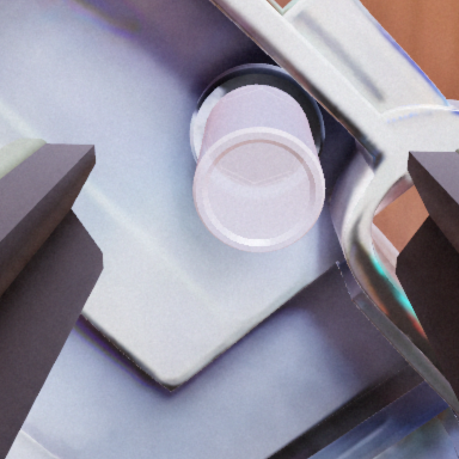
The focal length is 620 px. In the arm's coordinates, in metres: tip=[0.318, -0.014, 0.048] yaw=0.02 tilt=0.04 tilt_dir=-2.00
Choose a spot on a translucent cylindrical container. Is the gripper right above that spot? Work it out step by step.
Translucent cylindrical container: at (265, 135)
Where the gripper would land: (253, 171)
Offset right in the picture ≈ 0.002 m
Offset up in the picture ≈ 0.008 m
Picture right, in the arm's axes = (cos(yaw), sin(yaw)) = (cos(0.02), sin(0.02)) = (1.000, 0.020)
Picture up, in the arm's axes = (-sin(yaw), cos(yaw)) = (-0.020, 1.000)
Move = offset right · picture right + offset up · picture up = 0.002 · (1.000, 0.020) + 0.008 · (-0.020, 1.000) = (0.002, 0.008) m
New position = tip + move = (0.318, -0.014) + (0.002, 0.008) = (0.320, -0.006) m
Length of the move = √(0.002² + 0.008²) = 0.008 m
Lined up (within 0.02 m)? 0.008 < 0.02, so yes
